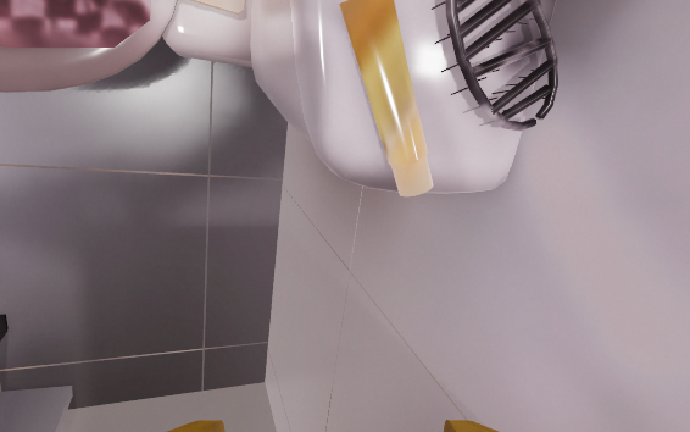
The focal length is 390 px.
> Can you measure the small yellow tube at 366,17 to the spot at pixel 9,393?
roughly 116.8 cm
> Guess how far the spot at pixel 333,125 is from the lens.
roughly 21.8 cm
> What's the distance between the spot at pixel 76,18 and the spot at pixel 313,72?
roughly 37.9 cm
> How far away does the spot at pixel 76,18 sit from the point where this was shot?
roughly 43.1 cm
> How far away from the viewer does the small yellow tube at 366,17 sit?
roughly 19.6 cm
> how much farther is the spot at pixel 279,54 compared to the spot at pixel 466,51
roughly 8.2 cm
